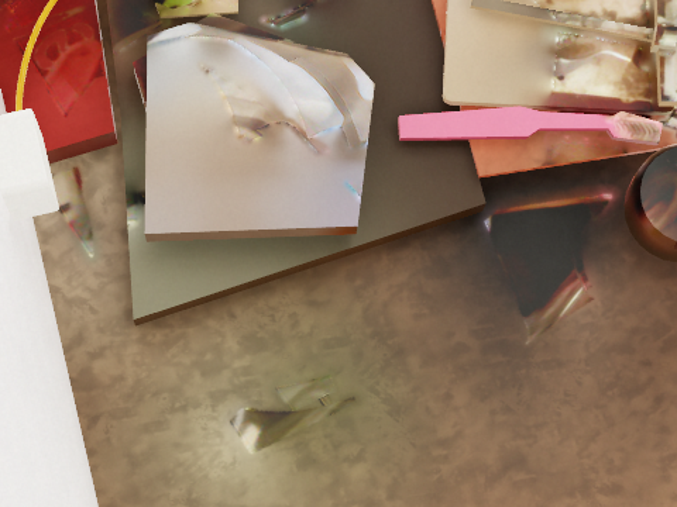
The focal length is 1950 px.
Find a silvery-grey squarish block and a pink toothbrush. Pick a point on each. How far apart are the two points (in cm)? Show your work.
Silvery-grey squarish block: at (224, 151), depth: about 96.8 cm
Pink toothbrush: at (421, 128), depth: about 100.6 cm
Offset in the image plane: about 9.8 cm
Depth offset = 100.6 - 96.8 = 3.8 cm
Total distance = sqrt(offset in the image plane^2 + depth offset^2) = sqrt(9.8^2 + 3.8^2) = 10.5 cm
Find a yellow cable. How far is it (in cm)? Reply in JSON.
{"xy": [17, 104], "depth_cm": 91.4}
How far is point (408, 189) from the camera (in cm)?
100.8
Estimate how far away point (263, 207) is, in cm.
96.4
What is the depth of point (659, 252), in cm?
101.5
